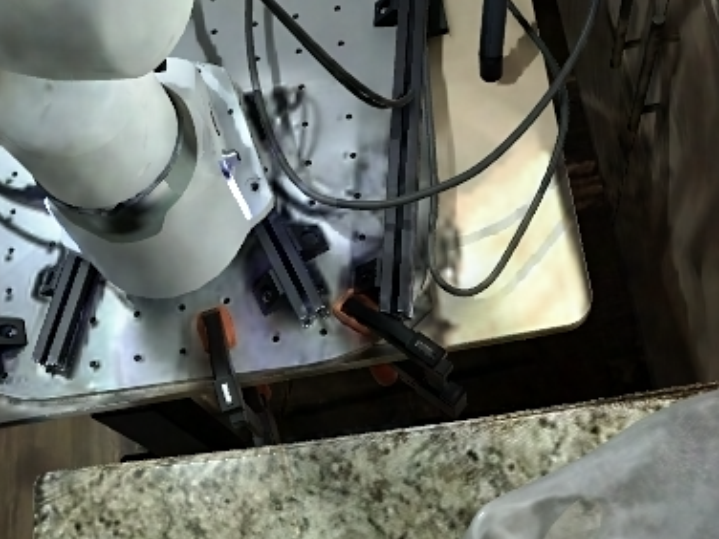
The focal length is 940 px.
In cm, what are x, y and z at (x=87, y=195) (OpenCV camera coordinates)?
(-18.5, -5.0, 62.8)

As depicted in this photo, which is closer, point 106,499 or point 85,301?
point 106,499

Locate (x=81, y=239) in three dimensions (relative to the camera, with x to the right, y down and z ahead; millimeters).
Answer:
(-221, -24, 735)

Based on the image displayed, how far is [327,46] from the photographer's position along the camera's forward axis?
2.885ft

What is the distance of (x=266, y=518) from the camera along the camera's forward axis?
63.5cm

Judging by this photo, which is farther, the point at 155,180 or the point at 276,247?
the point at 276,247

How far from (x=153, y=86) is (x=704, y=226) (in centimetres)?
60.8

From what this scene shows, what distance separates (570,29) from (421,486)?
1.108 m

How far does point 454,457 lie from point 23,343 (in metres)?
0.399

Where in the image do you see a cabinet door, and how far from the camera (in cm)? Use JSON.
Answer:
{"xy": [687, 207], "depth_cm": 102.5}

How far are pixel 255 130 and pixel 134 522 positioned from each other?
375 mm

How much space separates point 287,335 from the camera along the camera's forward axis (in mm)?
776

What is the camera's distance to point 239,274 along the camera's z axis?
2.635 ft

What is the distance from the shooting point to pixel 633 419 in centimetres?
62.8

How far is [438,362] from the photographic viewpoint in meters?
0.725

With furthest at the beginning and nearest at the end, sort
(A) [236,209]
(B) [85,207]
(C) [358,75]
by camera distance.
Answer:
(C) [358,75], (A) [236,209], (B) [85,207]

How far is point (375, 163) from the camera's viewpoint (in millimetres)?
825

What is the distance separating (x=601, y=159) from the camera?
1.469m
